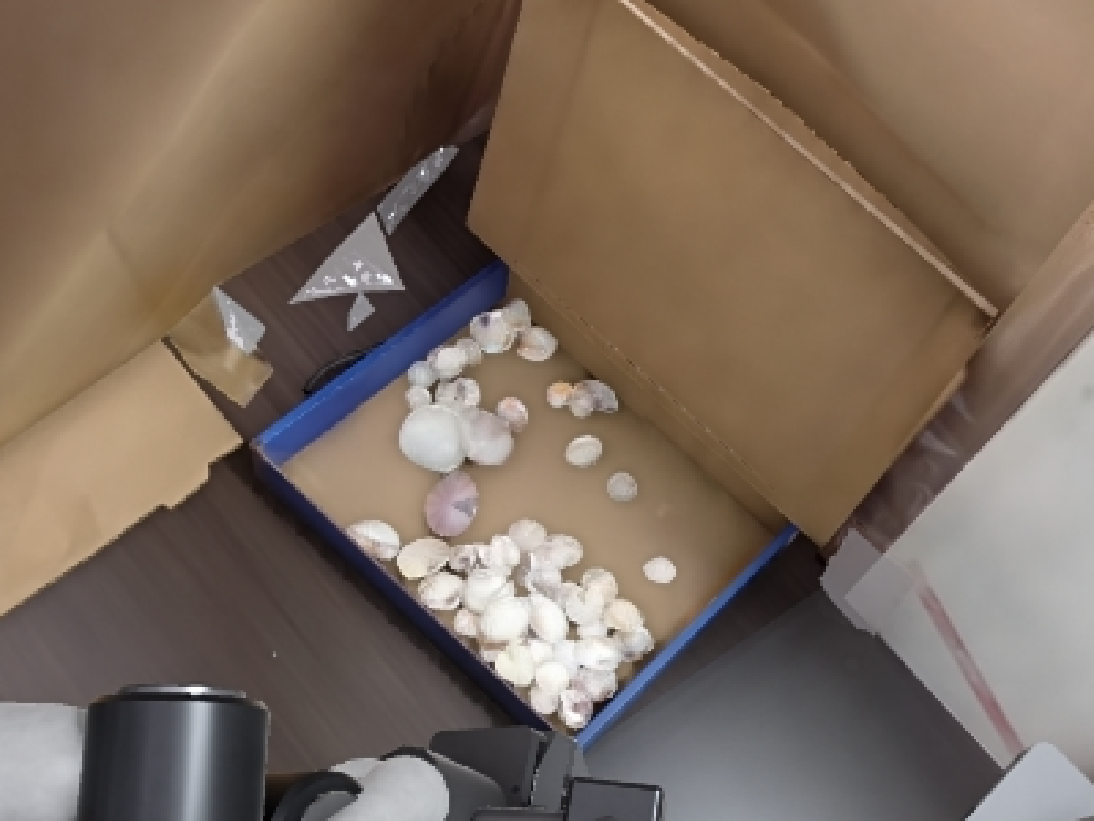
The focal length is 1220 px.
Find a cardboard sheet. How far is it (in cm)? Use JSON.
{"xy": [149, 400], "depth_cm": 75.3}
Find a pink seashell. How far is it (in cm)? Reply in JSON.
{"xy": [447, 513], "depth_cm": 75.3}
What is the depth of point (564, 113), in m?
0.696
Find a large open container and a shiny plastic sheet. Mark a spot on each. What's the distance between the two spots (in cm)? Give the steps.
Large open container: at (827, 302), depth ≈ 66.3 cm
Shiny plastic sheet: at (373, 264), depth ≈ 81.7 cm
Difference in the image plane ≈ 28.7 cm
Depth difference = 81.7 - 66.3 = 15.4 cm
Straight-line distance = √(difference in the image plane² + depth difference²) = √(28.7² + 15.4²) = 32.6 cm
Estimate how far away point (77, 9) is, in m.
0.453
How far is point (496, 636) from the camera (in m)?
0.716
